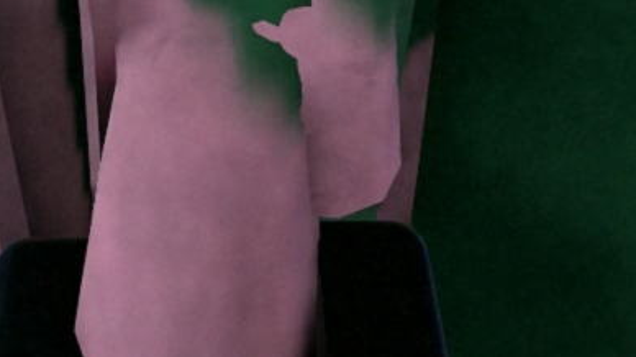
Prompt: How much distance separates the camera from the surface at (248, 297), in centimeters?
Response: 6.8 cm

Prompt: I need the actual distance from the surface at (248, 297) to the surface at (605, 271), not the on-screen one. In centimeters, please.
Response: 11.1 cm

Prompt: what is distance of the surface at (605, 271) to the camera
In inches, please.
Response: 6.8 in

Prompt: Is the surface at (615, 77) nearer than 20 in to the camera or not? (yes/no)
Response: yes

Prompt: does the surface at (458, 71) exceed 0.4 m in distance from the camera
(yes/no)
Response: no

